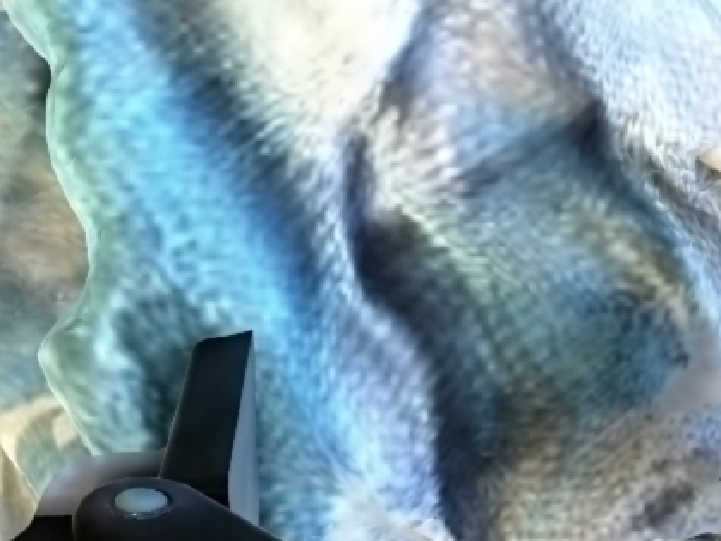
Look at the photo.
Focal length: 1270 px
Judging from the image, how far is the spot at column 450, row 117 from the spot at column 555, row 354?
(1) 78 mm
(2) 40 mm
2

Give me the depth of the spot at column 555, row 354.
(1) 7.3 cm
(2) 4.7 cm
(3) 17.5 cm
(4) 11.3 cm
3

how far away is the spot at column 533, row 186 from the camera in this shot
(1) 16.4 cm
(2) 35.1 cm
1

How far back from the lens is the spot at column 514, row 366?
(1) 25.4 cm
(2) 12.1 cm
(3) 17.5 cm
3

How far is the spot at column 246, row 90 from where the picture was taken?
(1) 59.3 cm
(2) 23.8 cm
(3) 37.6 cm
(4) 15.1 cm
4

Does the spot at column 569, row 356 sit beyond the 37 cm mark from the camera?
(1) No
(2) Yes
1

